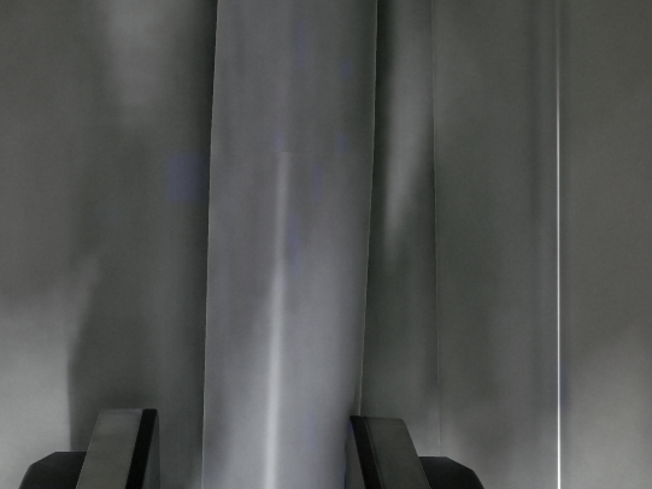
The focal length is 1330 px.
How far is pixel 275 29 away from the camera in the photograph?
141mm

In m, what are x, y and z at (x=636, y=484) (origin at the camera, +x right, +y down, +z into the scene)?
(0.035, 0.027, 0.152)

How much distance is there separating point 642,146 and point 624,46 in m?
0.011

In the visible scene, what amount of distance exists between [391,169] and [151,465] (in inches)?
1.96

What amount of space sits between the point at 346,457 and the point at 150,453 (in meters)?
0.025

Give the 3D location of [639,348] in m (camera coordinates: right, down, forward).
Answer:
(0.034, 0.011, 0.150)

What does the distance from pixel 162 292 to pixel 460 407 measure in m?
0.040

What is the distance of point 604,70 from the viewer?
0.143 metres

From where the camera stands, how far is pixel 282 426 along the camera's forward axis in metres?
0.146

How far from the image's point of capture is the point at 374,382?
170 millimetres

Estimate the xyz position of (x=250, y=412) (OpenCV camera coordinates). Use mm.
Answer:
(-8, 19, 147)

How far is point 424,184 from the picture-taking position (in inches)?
6.63

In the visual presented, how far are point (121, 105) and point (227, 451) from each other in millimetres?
41

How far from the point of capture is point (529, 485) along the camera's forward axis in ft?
0.499

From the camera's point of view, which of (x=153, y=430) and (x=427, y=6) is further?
(x=427, y=6)

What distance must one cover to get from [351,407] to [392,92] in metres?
0.040

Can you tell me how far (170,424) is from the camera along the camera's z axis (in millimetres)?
160

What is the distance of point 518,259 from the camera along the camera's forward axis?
0.491 ft

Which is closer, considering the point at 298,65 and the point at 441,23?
the point at 298,65

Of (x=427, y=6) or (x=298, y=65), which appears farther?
(x=427, y=6)

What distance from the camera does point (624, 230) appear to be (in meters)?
0.147
